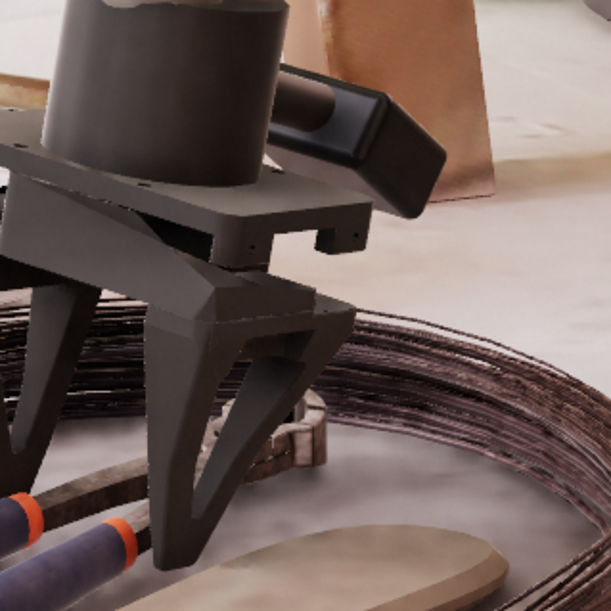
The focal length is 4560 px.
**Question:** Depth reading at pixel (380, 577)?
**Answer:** Around 115.9 cm.

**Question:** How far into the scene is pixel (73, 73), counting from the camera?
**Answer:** Around 114.5 cm.

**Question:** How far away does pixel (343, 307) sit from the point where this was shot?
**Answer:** Around 117.1 cm.

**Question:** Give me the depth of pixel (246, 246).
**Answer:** Around 112.1 cm.

